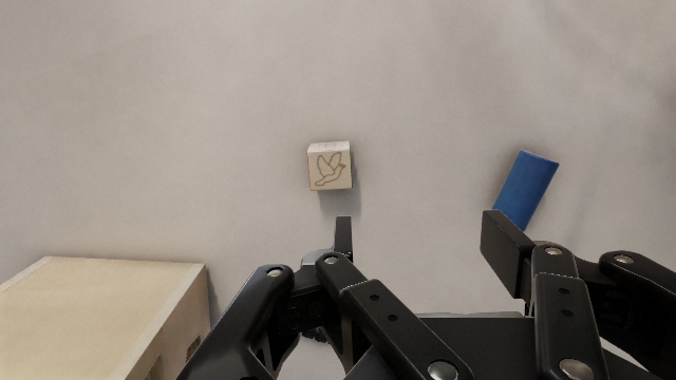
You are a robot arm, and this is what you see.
Guess how far the blue cylinder block at pixel (519, 204) is from the lens. Answer in inches.

10.6

how far away is the blue cylinder block at pixel (519, 204) from the spot at pixel (404, 334)
Answer in inches.

8.8

What is the true 3D distance from the spot at pixel (129, 53) to the spot at pixel (152, 201) (inches)?

4.5

The spot at pixel (449, 18) is how far from the camera (inches)?

10.0

Check: the spot at pixel (129, 53) nearer than 20 inches to camera? Reply YES or NO.

YES.

Report the depth value at the spot at pixel (276, 40). Answer in inches.

10.2

How much deeper does the spot at pixel (152, 201) sit in the image than the spot at pixel (333, 333) (inches)?

7.1

